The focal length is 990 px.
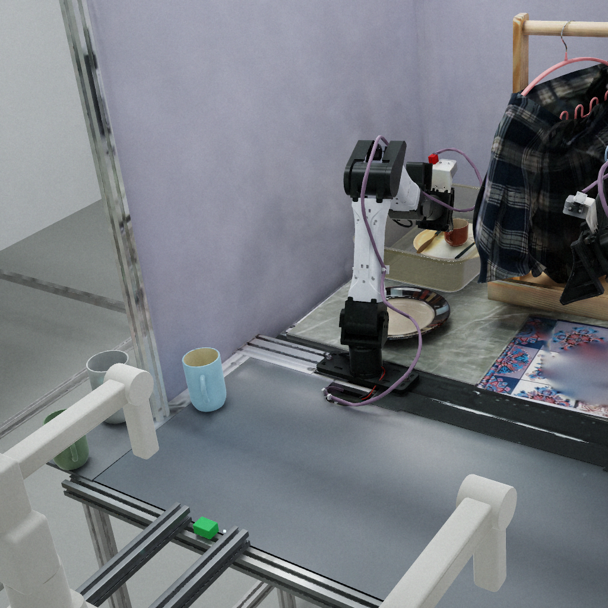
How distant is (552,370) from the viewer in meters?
1.875

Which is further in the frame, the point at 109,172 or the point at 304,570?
the point at 109,172

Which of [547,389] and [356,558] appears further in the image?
[547,389]

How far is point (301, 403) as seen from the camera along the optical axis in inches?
73.37

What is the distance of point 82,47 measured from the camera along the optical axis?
1.530m

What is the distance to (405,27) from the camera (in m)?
2.353

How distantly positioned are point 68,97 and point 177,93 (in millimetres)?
1301

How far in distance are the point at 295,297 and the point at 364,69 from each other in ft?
1.781

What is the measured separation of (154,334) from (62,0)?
62.7 cm

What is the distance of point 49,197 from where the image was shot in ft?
9.714

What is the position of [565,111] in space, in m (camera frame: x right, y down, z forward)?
(0.530, -0.389, 2.000)

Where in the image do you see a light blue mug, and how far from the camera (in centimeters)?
(206,394), 181.1 centimeters

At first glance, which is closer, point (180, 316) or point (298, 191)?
point (180, 316)

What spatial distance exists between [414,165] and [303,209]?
25.9 centimetres

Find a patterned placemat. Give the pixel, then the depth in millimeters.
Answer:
(540, 358), 1916 millimeters

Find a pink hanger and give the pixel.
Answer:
(566,62)

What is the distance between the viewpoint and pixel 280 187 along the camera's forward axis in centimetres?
207.5

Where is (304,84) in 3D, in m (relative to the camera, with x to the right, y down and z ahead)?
(0.001, -0.459, 2.067)

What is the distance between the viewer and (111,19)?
1.598 metres

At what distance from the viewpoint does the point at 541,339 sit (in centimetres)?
197.7
